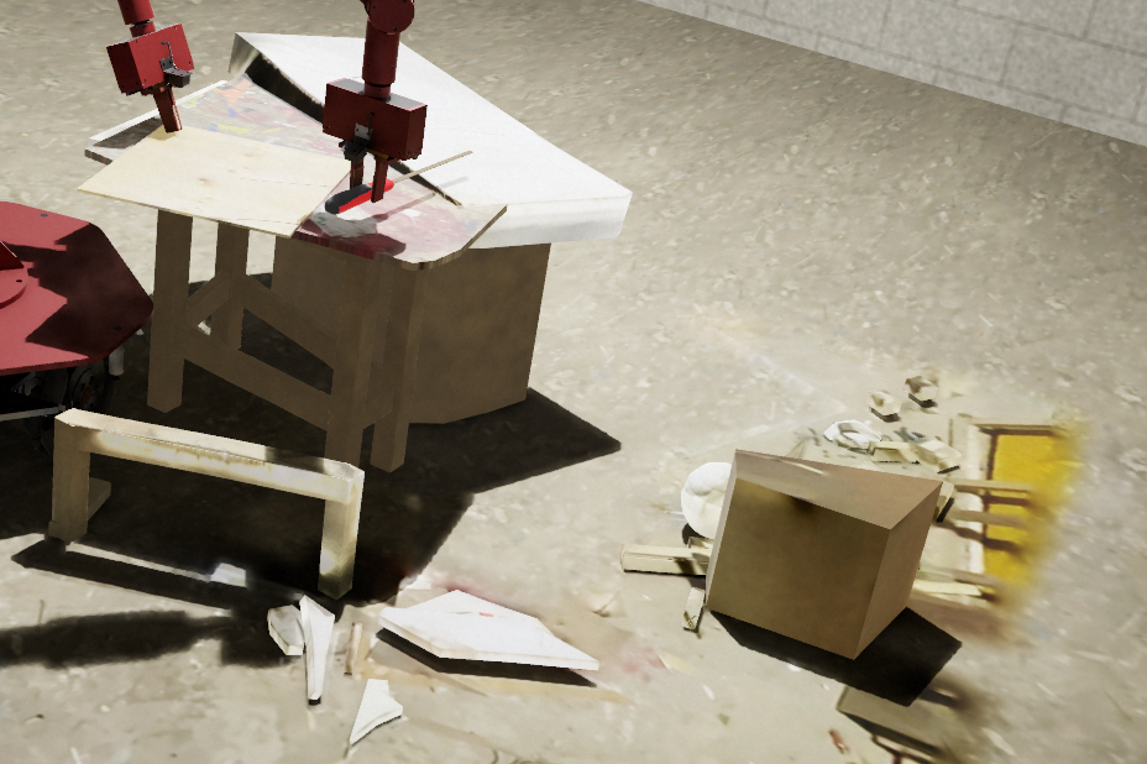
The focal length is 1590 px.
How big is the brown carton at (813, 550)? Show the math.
Real size ≈ 30.9 cm
Edge pixels: (717, 528), (915, 574)
Size in the image = √((915 - 717)² + (574 - 528)²) = 203 px
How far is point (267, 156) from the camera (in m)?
2.420
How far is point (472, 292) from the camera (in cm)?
258.3
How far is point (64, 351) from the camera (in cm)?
221.9
